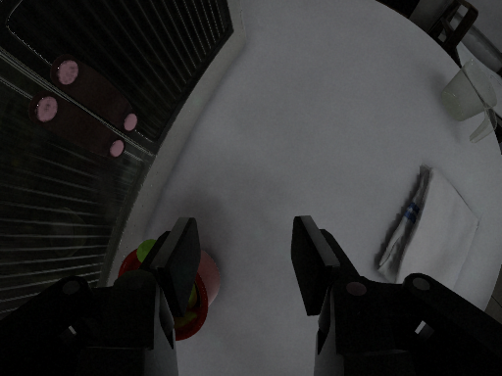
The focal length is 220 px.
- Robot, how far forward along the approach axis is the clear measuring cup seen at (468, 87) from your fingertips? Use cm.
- 12.9 centimeters.
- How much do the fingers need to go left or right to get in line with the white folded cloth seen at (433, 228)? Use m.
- 0.231 meters to the right.
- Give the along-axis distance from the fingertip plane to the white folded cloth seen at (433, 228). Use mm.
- 93 millimeters.
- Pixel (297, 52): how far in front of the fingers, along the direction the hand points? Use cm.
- 24.8 centimeters.
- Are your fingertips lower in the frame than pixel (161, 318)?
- No.
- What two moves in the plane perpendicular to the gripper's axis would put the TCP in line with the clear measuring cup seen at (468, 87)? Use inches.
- 12.4 inches to the right / 5.1 inches up.
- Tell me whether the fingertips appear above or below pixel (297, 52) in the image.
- Below.
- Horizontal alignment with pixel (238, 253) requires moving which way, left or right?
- Left.
